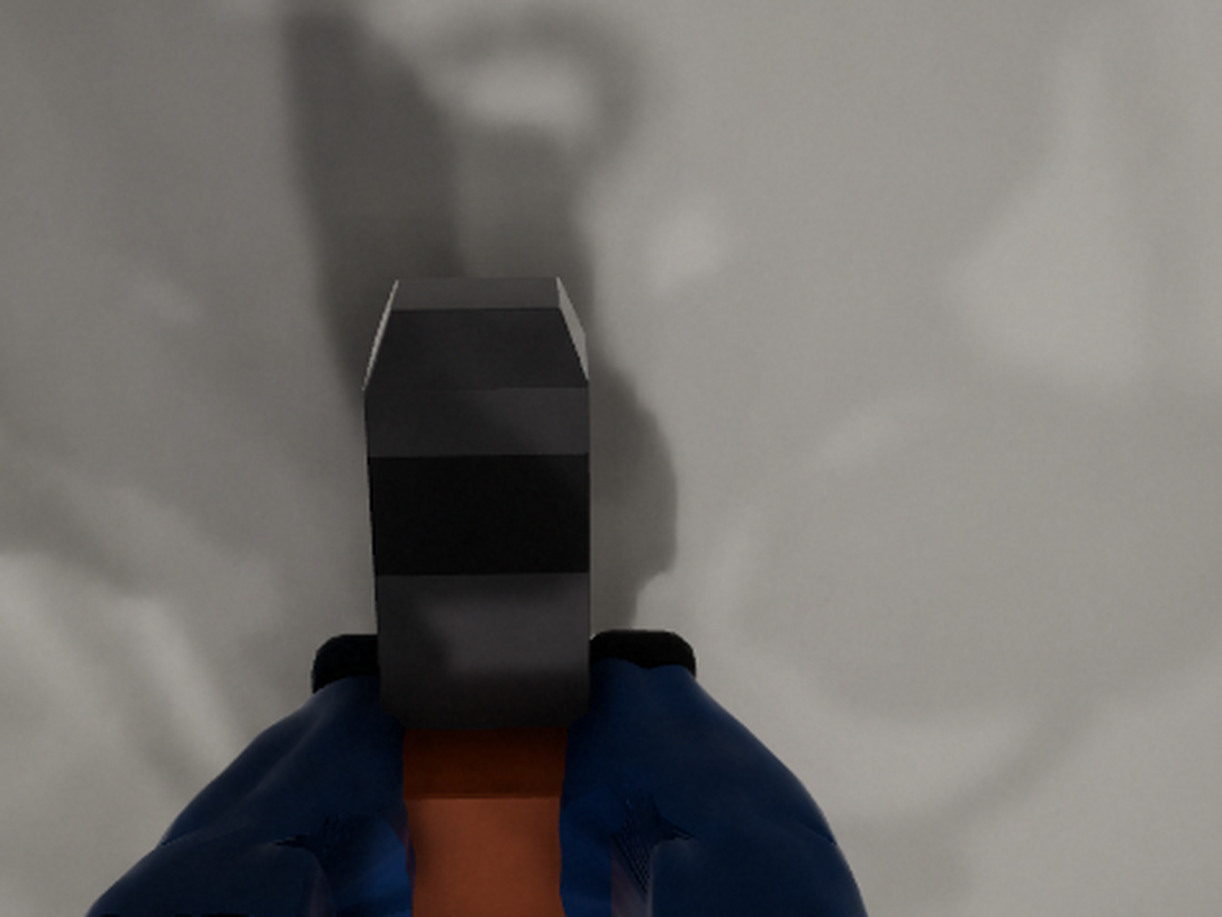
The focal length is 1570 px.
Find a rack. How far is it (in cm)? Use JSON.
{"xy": [463, 584], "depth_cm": 13.1}
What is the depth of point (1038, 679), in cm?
17.1
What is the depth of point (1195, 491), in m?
0.162
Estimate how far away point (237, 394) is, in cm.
15.8
